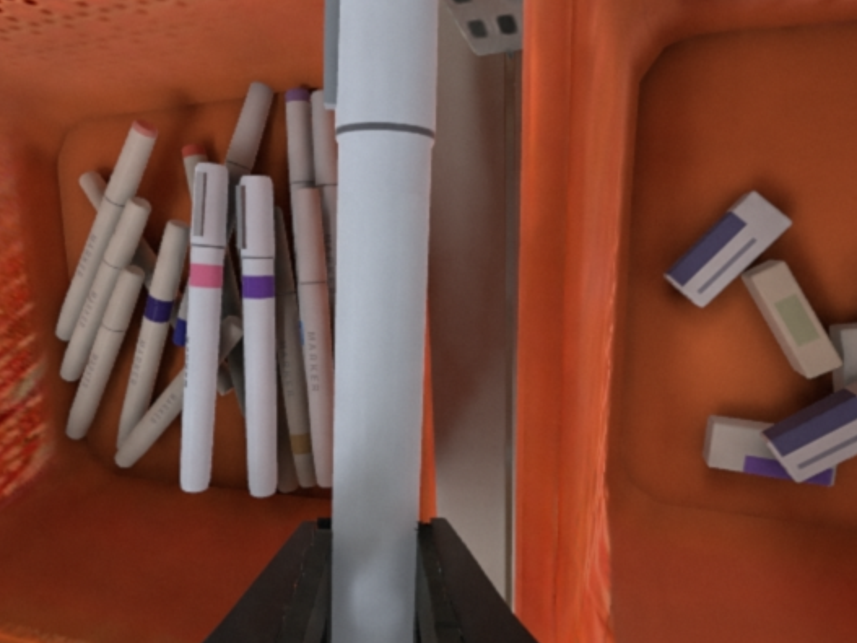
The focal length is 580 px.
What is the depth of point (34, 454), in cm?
29.4
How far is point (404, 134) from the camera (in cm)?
7.5
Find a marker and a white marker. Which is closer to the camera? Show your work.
Marker: at (308, 264), depth ≈ 23.8 cm
White marker: at (369, 261), depth ≈ 7.7 cm
Depths: 7.7 < 23.8
Closer: white marker
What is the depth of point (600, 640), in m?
0.170
